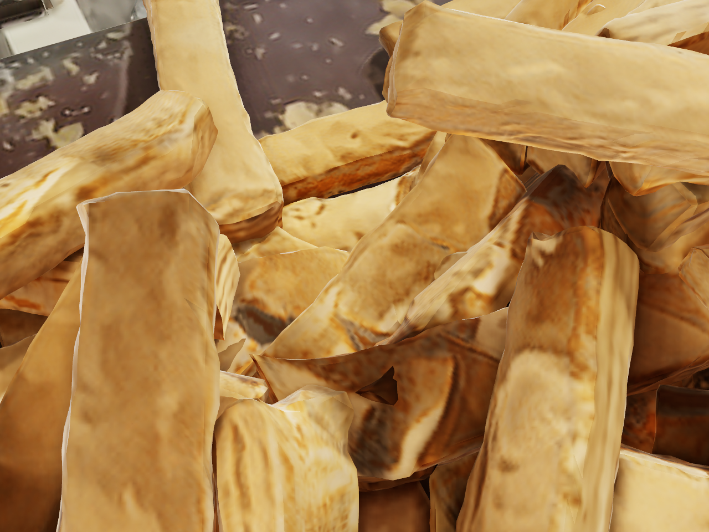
Q: Estimate depth: the spot at pixel (463, 467). (in millimetres) Return JSON.
A: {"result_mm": 235}
Q: Depth-wise, how much farther is the spot at pixel (227, 225) than the brown stick @ (118, 364) in millimetres? Return JSON.
A: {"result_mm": 101}
Q: How far away does the spot at pixel (83, 182) sit from the point where this was shot in millimetres? Return JSON.
A: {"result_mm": 245}
